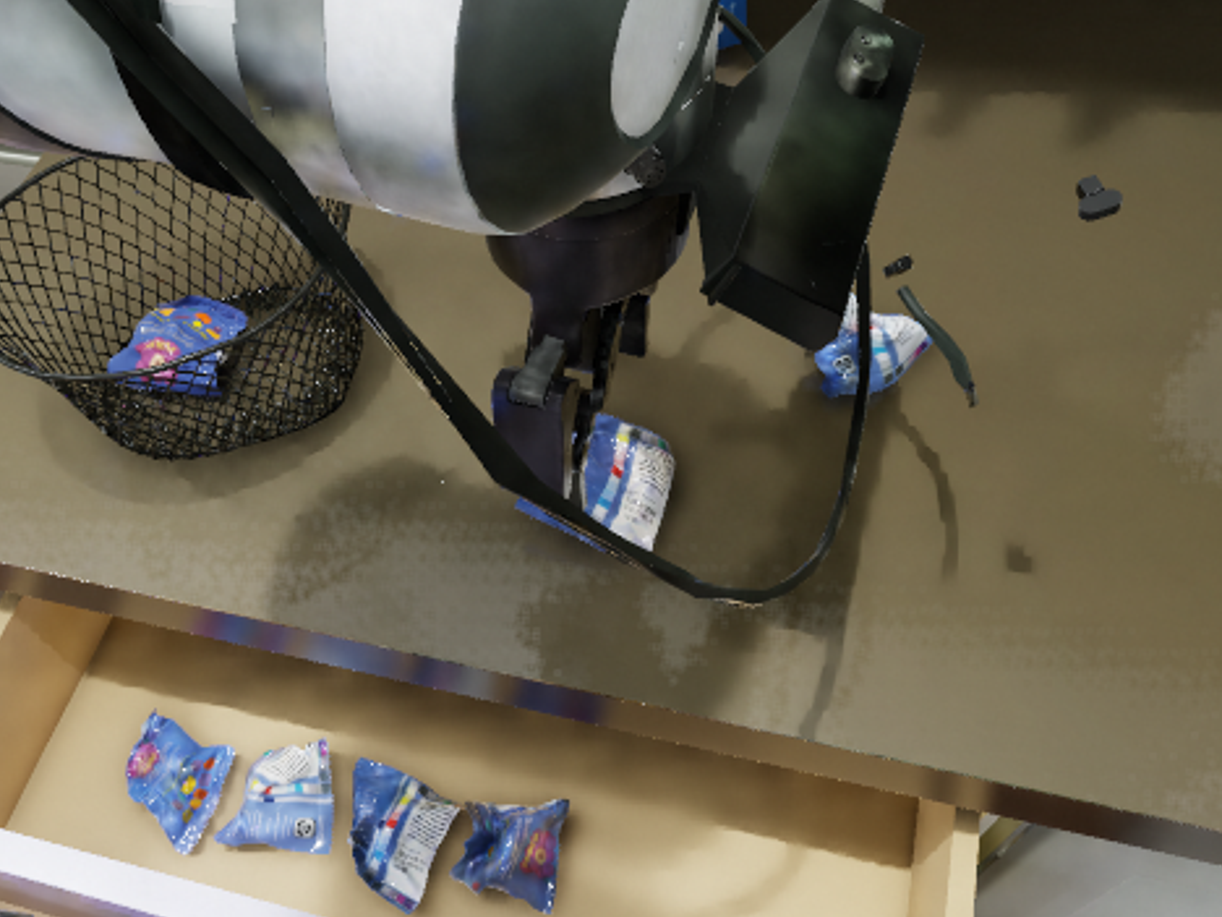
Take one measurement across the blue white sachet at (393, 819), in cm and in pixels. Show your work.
Real size ~ 6.9 cm
Endpoints: (363, 882), (414, 776)
Size in pixels = sqrt((414 - 363)**2 + (882 - 776)**2) = 118 px
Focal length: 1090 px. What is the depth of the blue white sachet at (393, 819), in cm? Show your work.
Distance = focal length * real size / size in pixels = 1090 * 6.9 / 118 = 63.7 cm
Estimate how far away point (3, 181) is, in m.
1.005
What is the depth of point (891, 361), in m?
0.568
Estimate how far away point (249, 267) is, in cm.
66.0
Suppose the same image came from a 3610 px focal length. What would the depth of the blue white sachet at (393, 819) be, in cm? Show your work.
Distance = focal length * real size / size in pixels = 3610 * 6.9 / 118 = 211.1 cm
